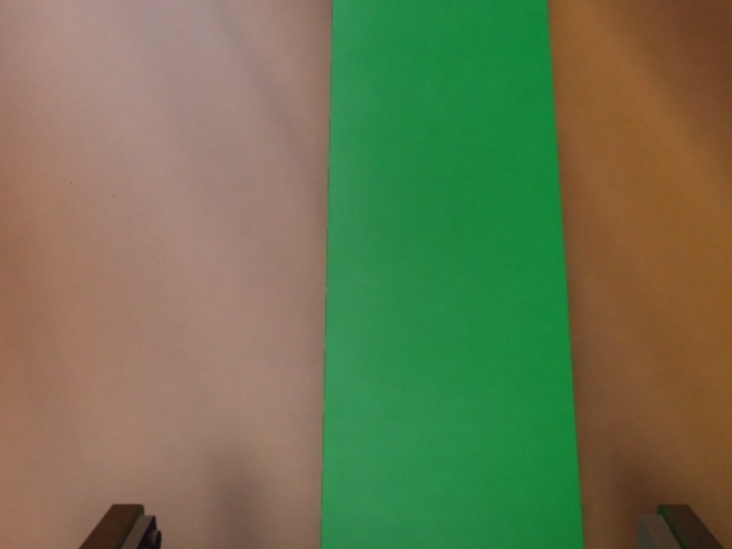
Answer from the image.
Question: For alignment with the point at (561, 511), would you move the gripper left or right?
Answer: Right

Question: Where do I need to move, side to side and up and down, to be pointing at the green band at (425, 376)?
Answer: Right: 1 centimeter, up: 1 centimeter

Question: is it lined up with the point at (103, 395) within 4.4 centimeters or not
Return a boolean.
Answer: False

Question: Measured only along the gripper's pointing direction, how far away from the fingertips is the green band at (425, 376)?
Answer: 4 centimeters

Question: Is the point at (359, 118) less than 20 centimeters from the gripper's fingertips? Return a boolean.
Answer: True

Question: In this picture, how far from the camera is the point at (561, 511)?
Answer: 14 centimeters

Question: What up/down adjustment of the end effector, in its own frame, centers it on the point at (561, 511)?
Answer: Down: 1 centimeter

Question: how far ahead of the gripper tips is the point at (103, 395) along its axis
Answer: 4 centimeters

